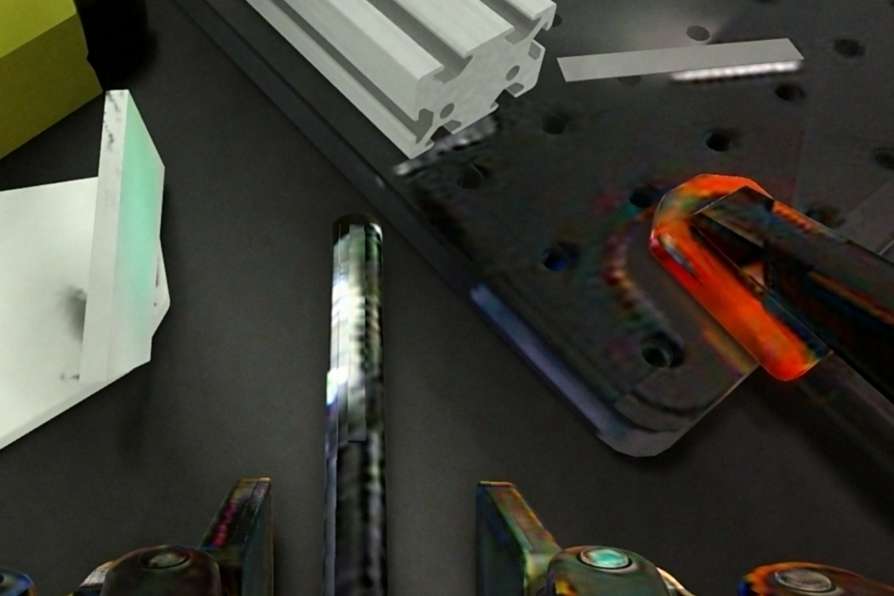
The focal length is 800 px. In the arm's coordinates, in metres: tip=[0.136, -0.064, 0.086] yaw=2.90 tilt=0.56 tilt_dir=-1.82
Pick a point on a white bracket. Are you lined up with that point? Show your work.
White bracket: at (77, 303)
Spot straight below the gripper: (369, 554)
Offset right in the picture ≈ -0.058 m
Offset up in the picture ≈ 0.046 m
Picture right, in the arm's axes = (cos(yaw), sin(yaw)) = (cos(2.90), sin(2.90)) = (-0.971, 0.239)
Picture up, in the arm's axes = (-sin(yaw), cos(yaw)) = (-0.239, -0.971)
Move = offset right × picture right + offset up × picture up = -0.058 × (-0.971, 0.239) + 0.046 × (-0.239, -0.971) = (0.045, -0.059) m
Target = tip + move = (0.136, -0.064) + (0.045, -0.059) = (0.181, -0.123) m
Length of the move = √(0.045² + (-0.059)²) = 0.074 m
Lined up (within 0.02 m)? 0.074 ≥ 0.02, so no
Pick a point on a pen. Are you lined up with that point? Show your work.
Pen: at (351, 428)
Spot straight below the gripper: (369, 554)
Offset right in the picture ≈ -0.003 m
Offset up in the picture ≈ 0.017 m
Picture right, in the arm's axes = (cos(yaw), sin(yaw)) = (cos(2.90), sin(2.90)) = (-0.971, 0.239)
Picture up, in the arm's axes = (-sin(yaw), cos(yaw)) = (-0.239, -0.971)
Move = offset right × picture right + offset up × picture up = -0.003 × (-0.971, 0.239) + 0.017 × (-0.239, -0.971) = (-0.001, -0.017) m
Target = tip + move = (0.136, -0.064) + (-0.001, -0.017) = (0.135, -0.081) m
Length of the move = √((-0.001)² + (-0.017)²) = 0.017 m
Lined up (within 0.02 m)? 0.017 < 0.02, so yes
